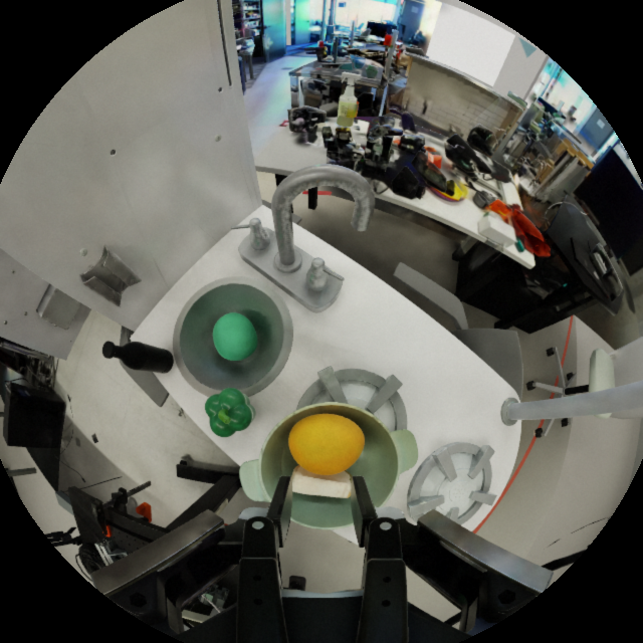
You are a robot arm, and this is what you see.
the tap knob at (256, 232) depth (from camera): 27.9 cm.
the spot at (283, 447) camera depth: 21.2 cm.
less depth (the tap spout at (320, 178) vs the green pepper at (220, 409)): The tap spout.
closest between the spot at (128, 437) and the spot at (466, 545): The spot at (466, 545).
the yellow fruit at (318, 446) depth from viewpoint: 16.3 cm.
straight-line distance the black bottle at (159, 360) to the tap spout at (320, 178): 25.7 cm.
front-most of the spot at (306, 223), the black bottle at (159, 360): The black bottle at (159, 360).
